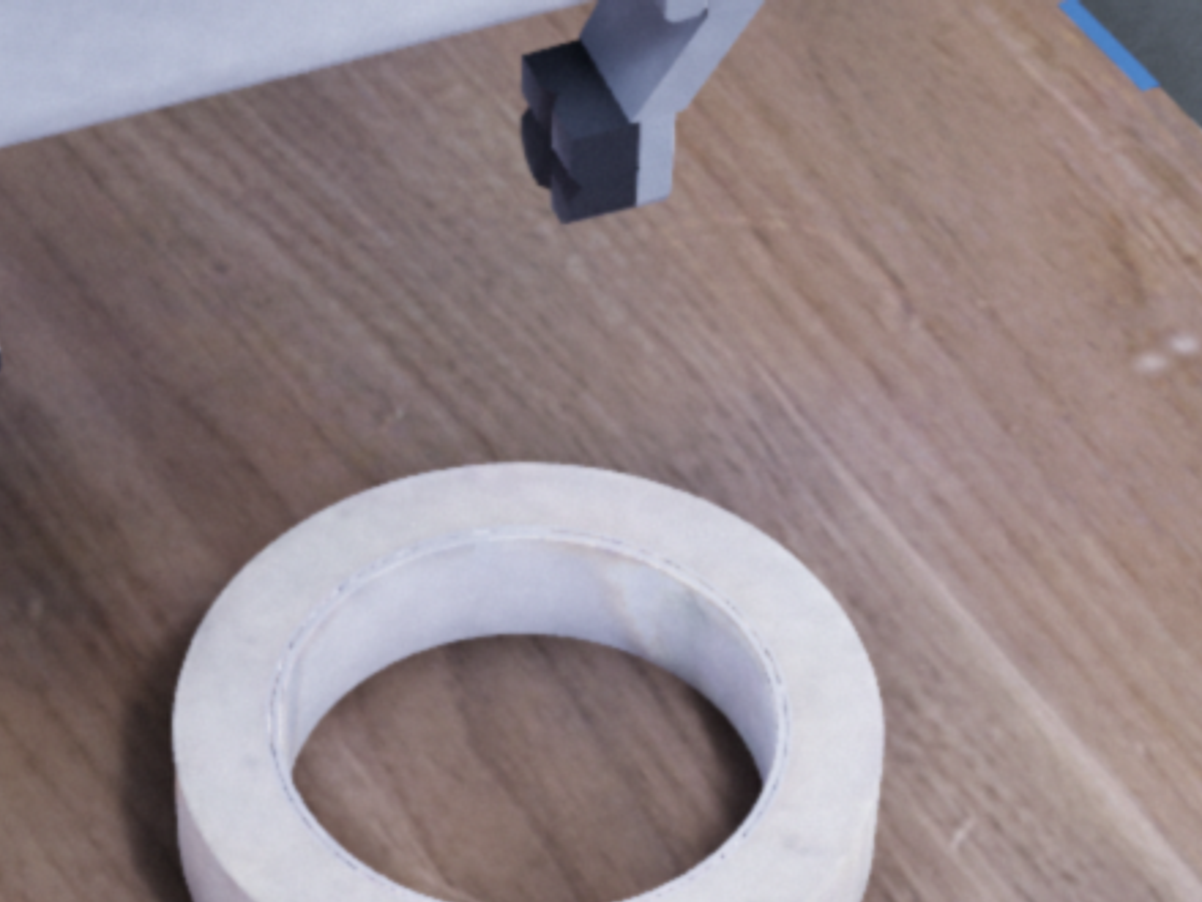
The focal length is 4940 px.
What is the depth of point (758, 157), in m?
0.919
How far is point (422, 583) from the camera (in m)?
0.820
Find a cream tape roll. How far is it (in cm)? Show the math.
Pixel: (378, 580)
Edges: (172, 722), (881, 722)
Apparent span = 881 − 172 = 709 px
Real span ≈ 11.4 cm
Distance = focal length × real span / apparent span = 4940 × 11.4 / 709 = 79.4 cm
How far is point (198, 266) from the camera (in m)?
0.896
